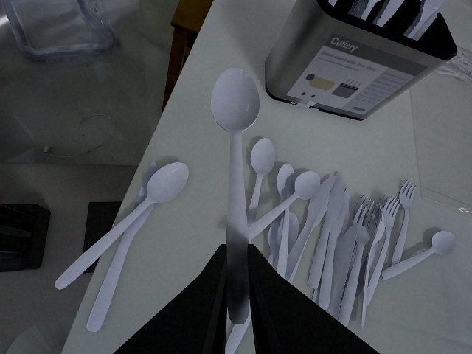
Query: How much further along its pointing direction must the tool tip go to reach the level of the white plastic fork at (388, 231)?
Result: 0.15 metres from the fingertips.
Query: How much farther forward along the tool axis is the white plastic knife at (345, 258) than the fingertips?
Result: Still 0.11 metres.
Query: Which horizontal and vertical shift centers the end effector on the white plastic knife at (345, 258)?
Result: Shift 0.13 metres to the right and 0.11 metres down.
Query: Which way is the white plastic fork at (388, 231) from the fingertips, left or right, and how far?
Result: About 0.19 metres to the right, I think.
